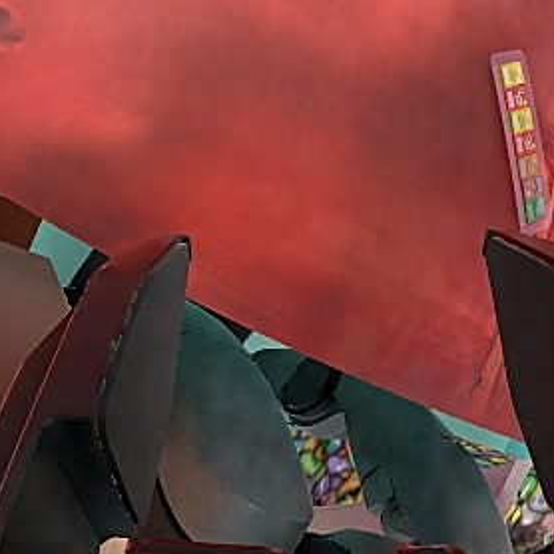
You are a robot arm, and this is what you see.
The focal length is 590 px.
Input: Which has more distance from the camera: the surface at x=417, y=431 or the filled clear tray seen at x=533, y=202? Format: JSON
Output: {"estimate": "surface at x=417, y=431"}
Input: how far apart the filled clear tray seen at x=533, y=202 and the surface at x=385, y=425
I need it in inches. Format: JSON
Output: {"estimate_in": 10.6}
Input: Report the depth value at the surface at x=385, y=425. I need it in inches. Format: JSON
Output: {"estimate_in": 22.3}
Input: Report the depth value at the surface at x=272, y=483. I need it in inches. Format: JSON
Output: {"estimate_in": 12.4}
